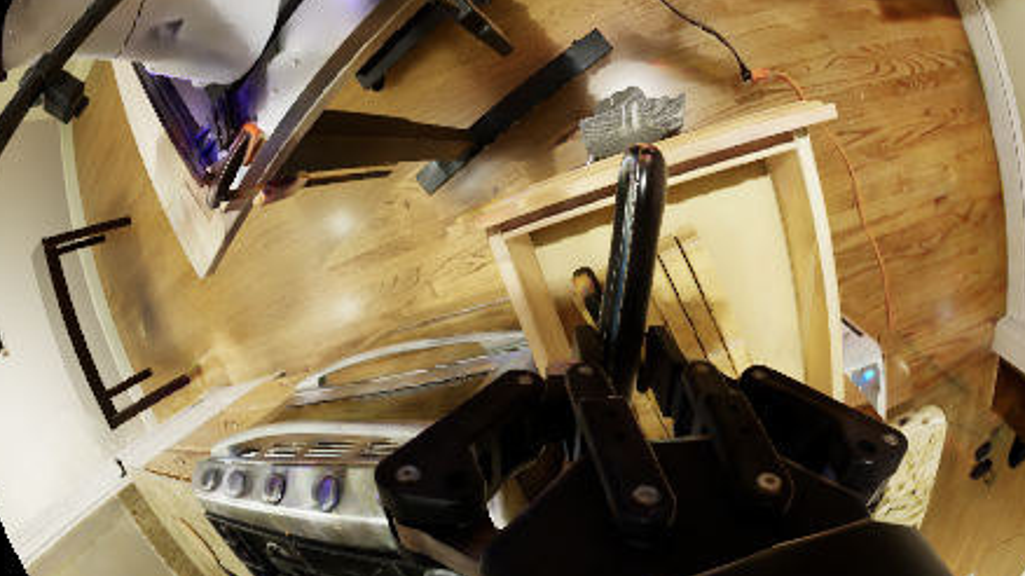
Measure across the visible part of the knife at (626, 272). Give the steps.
Real size ≈ 1.7 cm
Opposite edges: (606, 270), (652, 276)
Size in the image = √((652 − 606)² + (276 − 270)²) = 46 px
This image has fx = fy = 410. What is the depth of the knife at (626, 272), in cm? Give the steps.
Depth = focal length × real size / size in the image = 410 × 1.7 / 46 = 15.2 cm
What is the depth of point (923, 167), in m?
0.929
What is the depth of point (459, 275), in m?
1.315
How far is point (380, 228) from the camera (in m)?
1.330
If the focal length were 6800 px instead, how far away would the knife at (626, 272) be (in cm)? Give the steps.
Depth = focal length × real size / size in the image = 6800 × 1.7 / 46 = 251.3 cm
